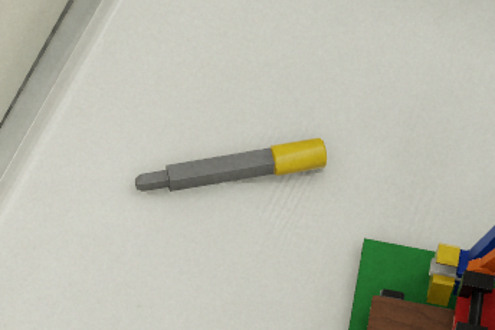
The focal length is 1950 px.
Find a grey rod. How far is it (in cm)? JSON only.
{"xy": [278, 160], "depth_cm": 118.4}
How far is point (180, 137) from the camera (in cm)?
121.1
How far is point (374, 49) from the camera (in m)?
1.258
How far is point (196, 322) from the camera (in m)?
1.137
